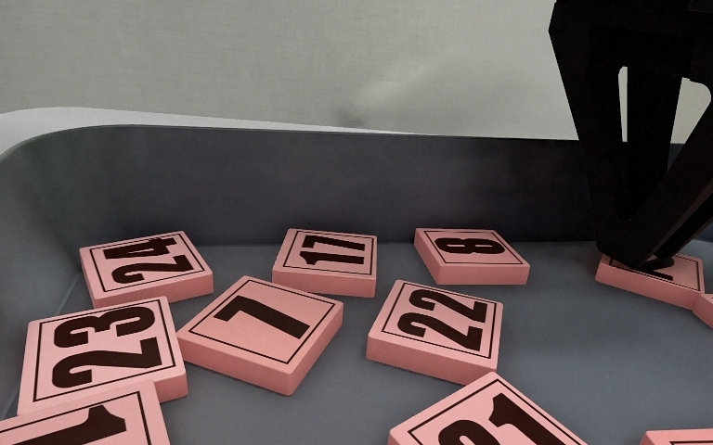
**Pixel (231, 365) to the number tile at (331, 255), how far, in inches? Roughly is fine.**
Taking depth into account, pixel (231, 365) and the number tile at (331, 255) are 2 in apart.

**distance from camera to the number tile at (331, 255), in inches? Roughly is fine.**
Seen from the camera, the number tile at (331, 255) lies at a depth of 6 in.

**Let me know the depth of pixel (186, 151). (in inches) Roughly is fine.**
The distance from the camera to pixel (186, 151) is 6 in.

**Is pixel (348, 300) farther from the camera than pixel (231, 365), or is it the other way around?**
Between pixel (348, 300) and pixel (231, 365), the more distant from the lens is pixel (348, 300).

**depth of pixel (210, 273)
(in inches) Roughly is fine.**
Pixel (210, 273) is at a depth of 6 in.

**Could you estimate how far pixel (564, 32) is from the camera, in inches? Roughly is fine.**
Pixel (564, 32) sits 6 in from the camera.

**camera to pixel (366, 425) distance pls
(in inches) Roughly is fine.**
The z-distance from the camera to pixel (366, 425) is 4 in.

